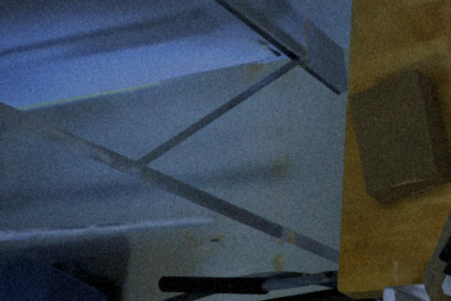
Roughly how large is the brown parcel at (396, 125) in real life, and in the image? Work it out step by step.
True size ≈ 20.0 cm
Edges: (387, 80), (412, 195)
Size in the image = sqrt((412 - 387)^2 + (195 - 80)^2) = 118 px
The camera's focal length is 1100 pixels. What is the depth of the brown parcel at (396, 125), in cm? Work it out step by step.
Depth = focal length * true size / size in the image = 1100 * 20.0 / 118 = 186.4 cm
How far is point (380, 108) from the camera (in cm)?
184.3
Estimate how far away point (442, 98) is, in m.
1.862
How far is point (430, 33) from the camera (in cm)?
191.6
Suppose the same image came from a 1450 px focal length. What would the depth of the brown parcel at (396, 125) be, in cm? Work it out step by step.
Depth = focal length * true size / size in the image = 1450 * 20.0 / 118 = 245.8 cm
